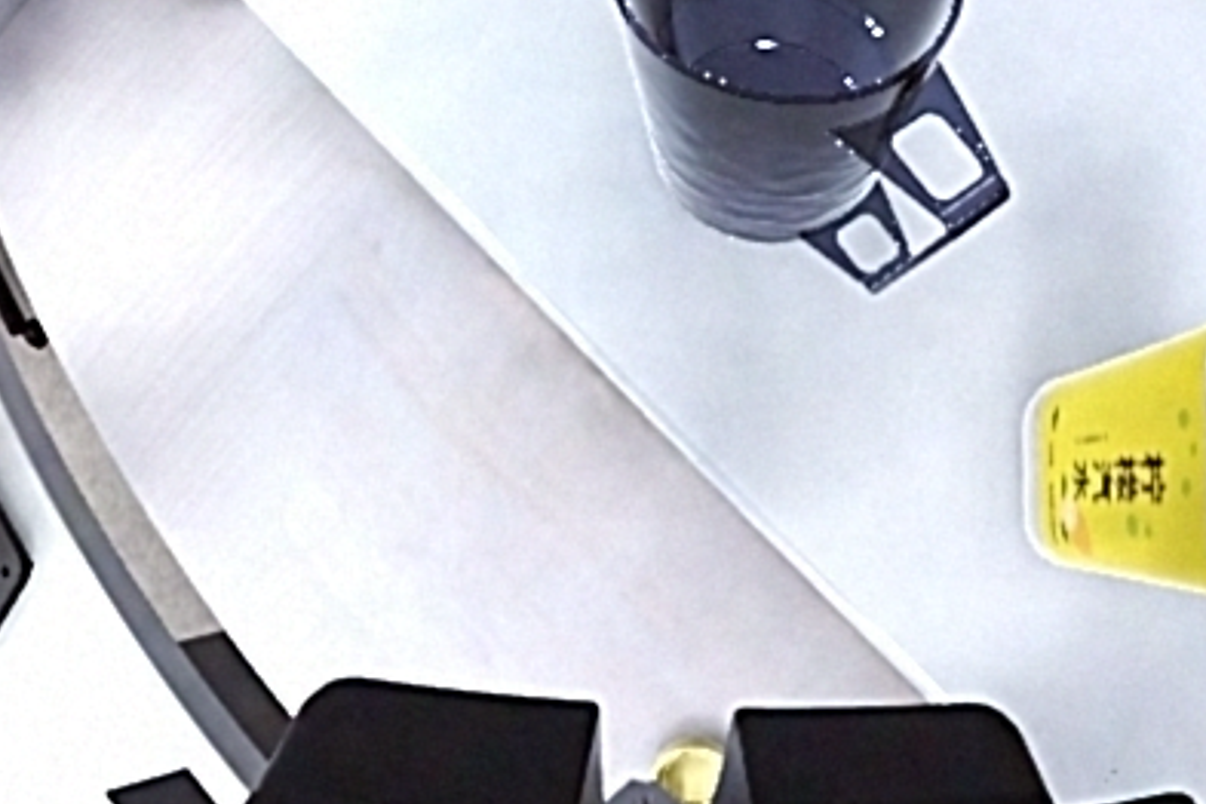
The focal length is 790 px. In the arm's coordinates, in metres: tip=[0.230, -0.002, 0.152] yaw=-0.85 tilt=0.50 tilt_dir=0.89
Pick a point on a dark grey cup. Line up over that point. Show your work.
Dark grey cup: pixel (805, 23)
Spot straight below the gripper: (676, 663)
Error right in the picture ~ 0.033 m
Error up in the picture ~ 0.192 m
Picture right, in the arm's axes = (cos(yaw), sin(yaw)) = (cos(-0.85), sin(-0.85)) = (0.660, -0.751)
Picture up, in the arm's axes = (-sin(yaw), cos(yaw)) = (0.751, 0.660)
Move = error right * picture right + error up * picture up = 0.033 * (0.660, -0.751) + 0.192 * (0.751, 0.660) = (0.166, 0.102) m
New position = tip + move = (0.230, -0.002) + (0.166, 0.102) = (0.396, 0.100) m
Length of the move = sqrt(0.166**2 + 0.102**2) = 0.195 m
Lined up before the move (within 0.02 m)? 0.195 >= 0.02, so no
